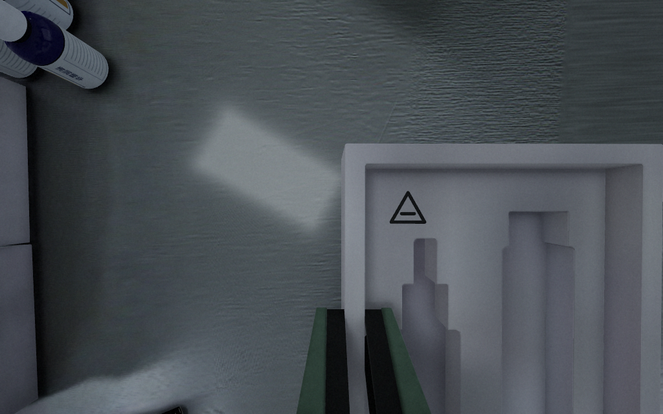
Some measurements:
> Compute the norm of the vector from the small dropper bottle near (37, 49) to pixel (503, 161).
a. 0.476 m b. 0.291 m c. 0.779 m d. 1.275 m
b
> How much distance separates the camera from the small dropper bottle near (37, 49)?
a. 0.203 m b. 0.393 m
a
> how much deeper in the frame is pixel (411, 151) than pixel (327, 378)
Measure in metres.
0.025 m
